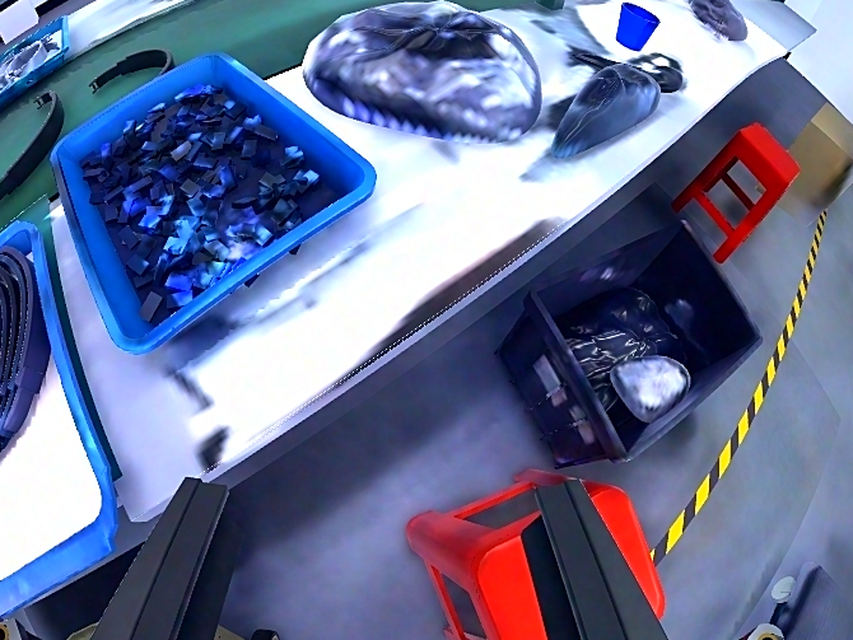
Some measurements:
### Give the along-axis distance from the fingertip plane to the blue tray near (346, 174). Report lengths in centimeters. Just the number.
29.1

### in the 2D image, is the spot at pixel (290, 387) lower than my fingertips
no

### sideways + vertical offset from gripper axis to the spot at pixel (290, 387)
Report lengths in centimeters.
7.3 left, 8.5 down

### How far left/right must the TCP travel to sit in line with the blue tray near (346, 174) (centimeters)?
3.6 left

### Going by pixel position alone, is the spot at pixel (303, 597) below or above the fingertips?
below

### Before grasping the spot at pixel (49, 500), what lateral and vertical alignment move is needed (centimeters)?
28.0 left, 15.1 down

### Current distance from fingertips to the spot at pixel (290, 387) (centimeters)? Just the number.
20.7

